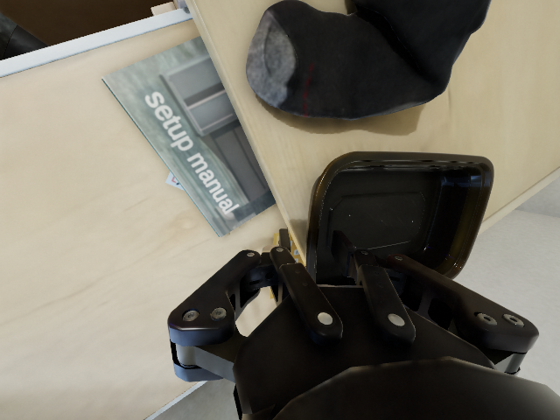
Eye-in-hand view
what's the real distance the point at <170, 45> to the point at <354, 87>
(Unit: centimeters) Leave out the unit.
14.8
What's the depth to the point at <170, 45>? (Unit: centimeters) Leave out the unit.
14.9
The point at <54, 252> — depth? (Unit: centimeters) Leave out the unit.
15.9
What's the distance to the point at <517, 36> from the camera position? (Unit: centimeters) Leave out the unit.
21.9
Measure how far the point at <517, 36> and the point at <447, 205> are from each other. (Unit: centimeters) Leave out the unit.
20.3
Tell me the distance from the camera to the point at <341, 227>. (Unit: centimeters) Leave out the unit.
20.4
